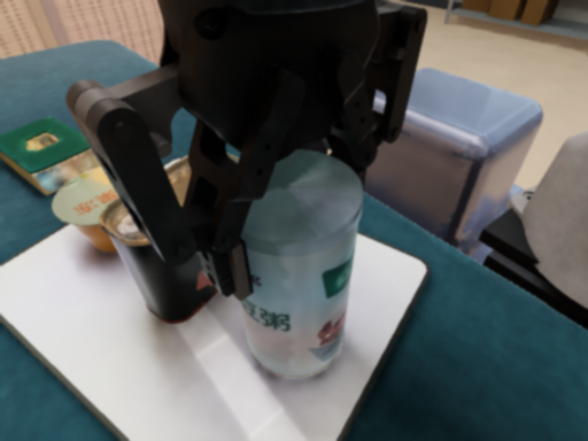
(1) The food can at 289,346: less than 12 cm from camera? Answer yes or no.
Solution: no
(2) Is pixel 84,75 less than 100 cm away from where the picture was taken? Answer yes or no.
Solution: yes
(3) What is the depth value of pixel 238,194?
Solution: Roughly 12.4 cm.
